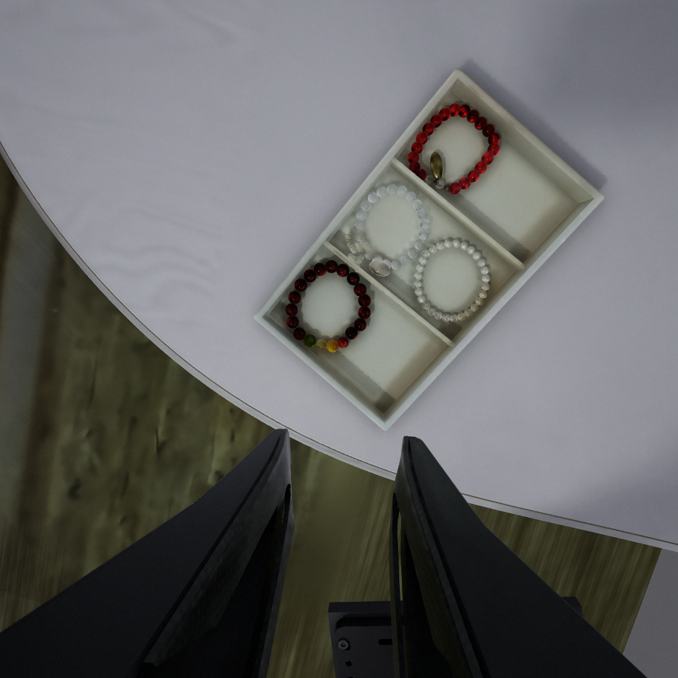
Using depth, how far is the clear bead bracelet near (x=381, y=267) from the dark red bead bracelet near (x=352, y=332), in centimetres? Estimated: 5.5 cm.
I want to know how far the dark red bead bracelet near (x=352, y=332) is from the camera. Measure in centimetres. Maybe 33.5 cm.
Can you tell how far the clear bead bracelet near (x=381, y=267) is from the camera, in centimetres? Estimated at 32.7 cm.
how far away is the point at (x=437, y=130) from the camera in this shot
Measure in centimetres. Looks like 31.9 cm.
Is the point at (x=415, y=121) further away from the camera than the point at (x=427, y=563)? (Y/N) Y
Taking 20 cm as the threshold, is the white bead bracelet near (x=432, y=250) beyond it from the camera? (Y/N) Y
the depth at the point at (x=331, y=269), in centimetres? I'd estimate 33.1 cm.
